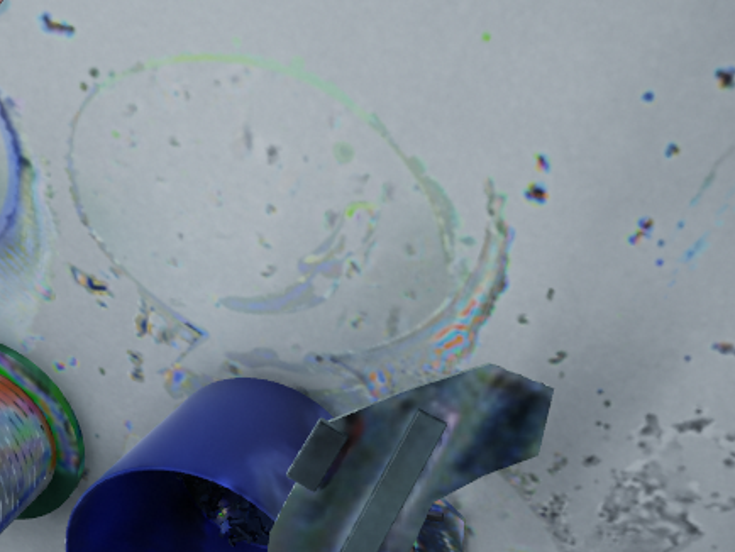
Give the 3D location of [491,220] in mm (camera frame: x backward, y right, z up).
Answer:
(-206, 29, 13)

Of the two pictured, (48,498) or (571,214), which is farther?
(48,498)

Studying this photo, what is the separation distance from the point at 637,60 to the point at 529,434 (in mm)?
88

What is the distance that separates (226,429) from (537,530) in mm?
88

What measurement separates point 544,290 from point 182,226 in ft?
0.30

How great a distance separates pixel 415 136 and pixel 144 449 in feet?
0.31

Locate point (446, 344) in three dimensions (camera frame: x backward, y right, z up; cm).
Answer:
(-22.1, 2.0, -1.7)

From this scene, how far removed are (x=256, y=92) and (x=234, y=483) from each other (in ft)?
0.29

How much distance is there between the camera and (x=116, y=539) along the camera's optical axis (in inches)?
9.09

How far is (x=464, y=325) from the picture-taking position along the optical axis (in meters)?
0.22

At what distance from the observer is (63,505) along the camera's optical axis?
0.28m

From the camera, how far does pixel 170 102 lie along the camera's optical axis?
0.708ft

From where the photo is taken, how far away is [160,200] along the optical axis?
0.745 feet

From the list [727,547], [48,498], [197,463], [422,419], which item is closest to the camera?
[422,419]

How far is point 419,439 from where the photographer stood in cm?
13.7

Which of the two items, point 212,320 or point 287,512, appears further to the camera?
point 212,320

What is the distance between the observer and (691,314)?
202mm

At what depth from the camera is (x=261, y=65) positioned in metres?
0.21

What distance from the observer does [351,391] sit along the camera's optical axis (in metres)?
0.23

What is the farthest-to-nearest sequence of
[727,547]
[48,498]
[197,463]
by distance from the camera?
[48,498]
[727,547]
[197,463]

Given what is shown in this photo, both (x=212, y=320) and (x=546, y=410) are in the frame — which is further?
(x=212, y=320)

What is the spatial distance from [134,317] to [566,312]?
115mm

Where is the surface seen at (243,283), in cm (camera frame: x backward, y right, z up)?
(-23.0, -3.2, -0.2)
